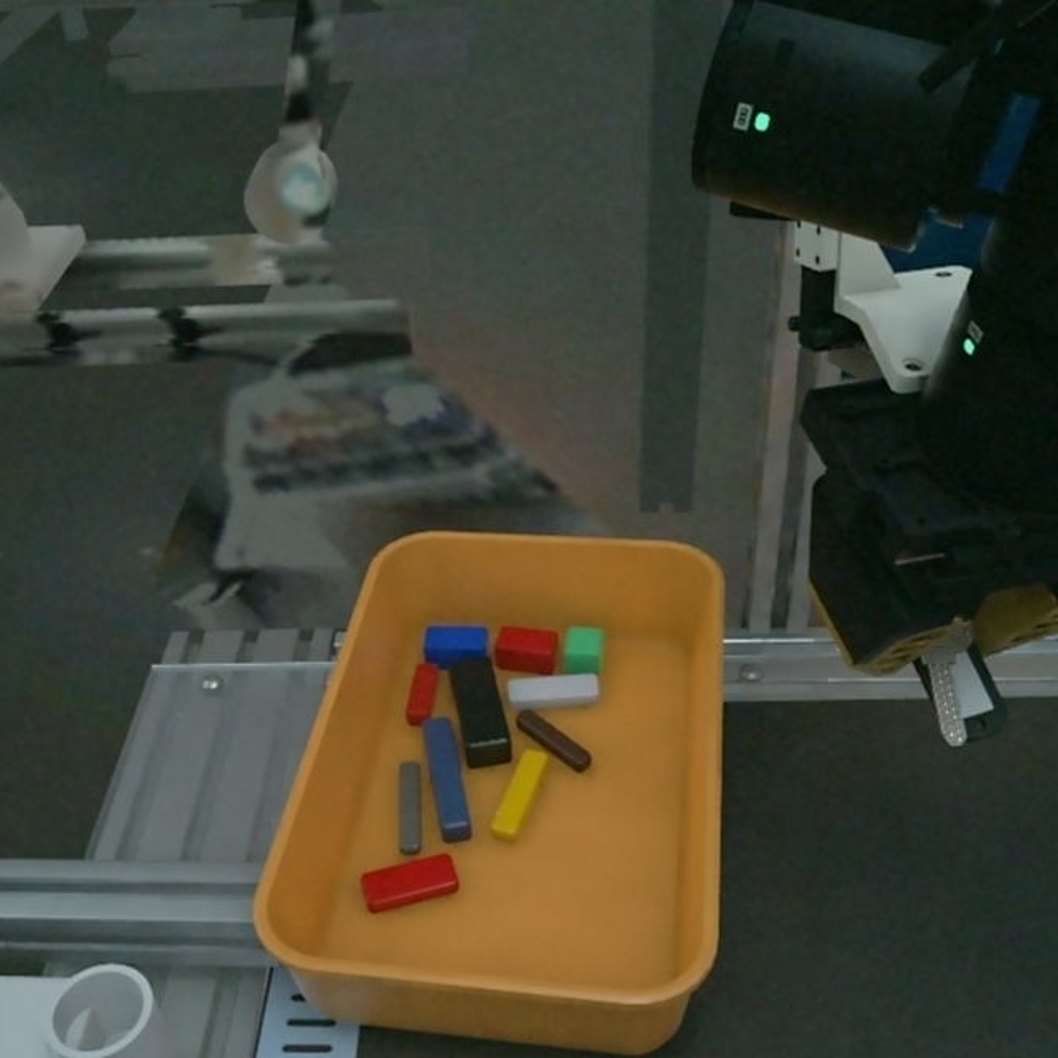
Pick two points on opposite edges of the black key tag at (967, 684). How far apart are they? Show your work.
Real size ≈ 2.2 cm
Opposite edges: (928, 700), (990, 675)
Size in the image = √((990 − 928)² + (700 − 675)²) = 67 px
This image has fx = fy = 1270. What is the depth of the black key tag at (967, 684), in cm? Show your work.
Depth = focal length × real size ÷ size in the image = 1270 × 2.2 ÷ 67 = 41.7 cm
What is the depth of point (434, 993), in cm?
45.1
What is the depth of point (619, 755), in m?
0.58
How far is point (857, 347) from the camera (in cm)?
40.8
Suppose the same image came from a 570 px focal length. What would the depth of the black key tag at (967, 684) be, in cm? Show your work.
Depth = focal length × real size ÷ size in the image = 570 × 2.2 ÷ 67 = 18.7 cm
